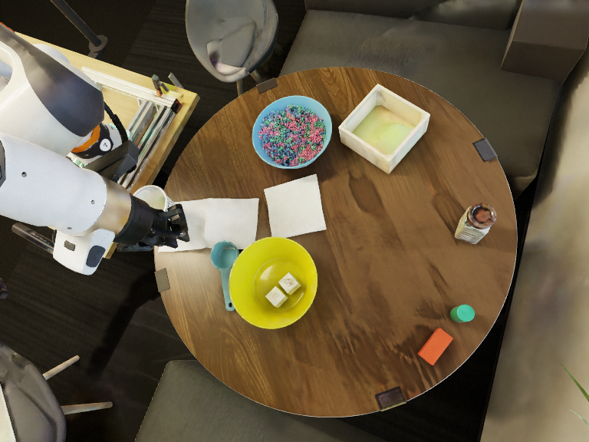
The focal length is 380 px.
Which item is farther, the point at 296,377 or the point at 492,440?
the point at 492,440

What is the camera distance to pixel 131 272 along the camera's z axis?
2.05m

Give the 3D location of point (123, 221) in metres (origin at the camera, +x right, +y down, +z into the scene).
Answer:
(-0.231, 0.001, 0.510)

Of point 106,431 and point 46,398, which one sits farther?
point 106,431

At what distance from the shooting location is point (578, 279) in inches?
40.19

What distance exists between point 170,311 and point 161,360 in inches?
48.13

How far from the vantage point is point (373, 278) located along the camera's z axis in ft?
2.46

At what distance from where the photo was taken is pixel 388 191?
794 millimetres

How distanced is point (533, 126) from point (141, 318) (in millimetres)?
1976

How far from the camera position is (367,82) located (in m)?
0.88

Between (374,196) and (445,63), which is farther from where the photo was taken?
(445,63)

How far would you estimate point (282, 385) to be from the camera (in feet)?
2.38

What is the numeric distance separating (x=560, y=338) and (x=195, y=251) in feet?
3.28

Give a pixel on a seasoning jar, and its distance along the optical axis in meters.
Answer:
(462,228), 0.673 meters

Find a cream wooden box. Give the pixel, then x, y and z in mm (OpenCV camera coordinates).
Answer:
(391,129), at (213, -202, 827)

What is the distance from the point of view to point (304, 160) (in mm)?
805

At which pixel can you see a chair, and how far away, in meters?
(37, 406), 1.451 meters

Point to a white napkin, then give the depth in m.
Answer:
(289, 216), 0.819 m

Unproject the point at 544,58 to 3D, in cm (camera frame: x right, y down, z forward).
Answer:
(92.0, -59.6, 138.2)

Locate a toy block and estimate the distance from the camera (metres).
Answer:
[274, 295], 0.742 metres

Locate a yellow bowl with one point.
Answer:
(257, 282)

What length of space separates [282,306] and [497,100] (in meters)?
1.26

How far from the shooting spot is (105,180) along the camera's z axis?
49.3 centimetres
